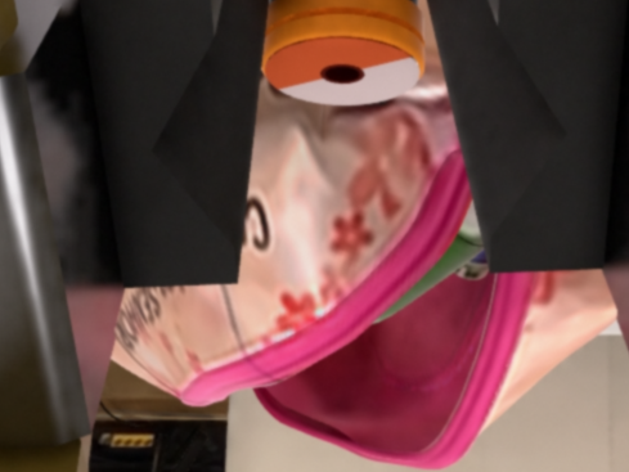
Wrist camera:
the depth at the spot at pixel x=627, y=205, in millimeters? Leave out the unit. -> 69
the depth at the spot at pixel x=305, y=293, in millimeters? Leave out the unit. -> 227
the depth at the spot at pixel x=618, y=216, in millimeters? Leave out the unit. -> 72
the depth at the spot at pixel x=582, y=423, in millimeters? Leave out the unit. -> 481
the depth at the spot at pixel x=311, y=18, in millimeters? Leave out the unit. -> 118
